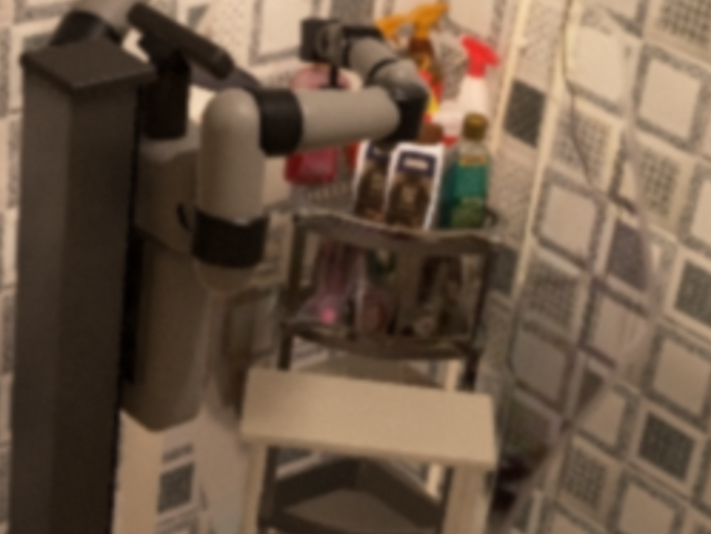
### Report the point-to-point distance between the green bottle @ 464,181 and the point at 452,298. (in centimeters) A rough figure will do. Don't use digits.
Twenty-three centimetres.

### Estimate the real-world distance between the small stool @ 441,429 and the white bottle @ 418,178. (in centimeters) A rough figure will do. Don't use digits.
Forty-one centimetres.

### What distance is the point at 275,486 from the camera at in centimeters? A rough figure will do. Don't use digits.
Three hundred forty-three centimetres.

